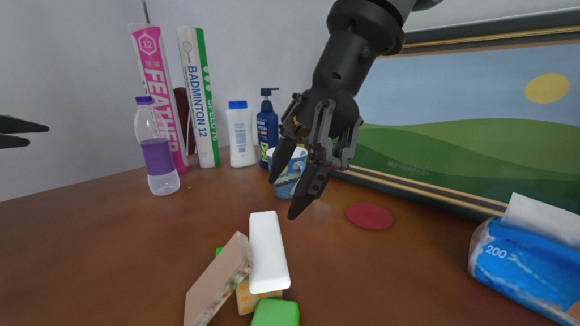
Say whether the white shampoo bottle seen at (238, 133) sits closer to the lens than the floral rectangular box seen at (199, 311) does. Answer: No.
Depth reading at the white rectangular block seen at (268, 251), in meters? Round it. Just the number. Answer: 0.26
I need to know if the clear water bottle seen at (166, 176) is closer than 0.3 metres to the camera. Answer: No.
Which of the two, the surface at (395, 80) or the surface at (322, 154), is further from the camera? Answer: surface at (395, 80)
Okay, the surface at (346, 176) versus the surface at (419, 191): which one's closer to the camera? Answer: surface at (419, 191)
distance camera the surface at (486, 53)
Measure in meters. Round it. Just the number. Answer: 0.37
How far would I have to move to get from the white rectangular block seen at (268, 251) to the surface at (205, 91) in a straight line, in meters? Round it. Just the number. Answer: 0.51
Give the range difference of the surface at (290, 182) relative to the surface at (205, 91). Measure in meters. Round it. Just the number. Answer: -0.14
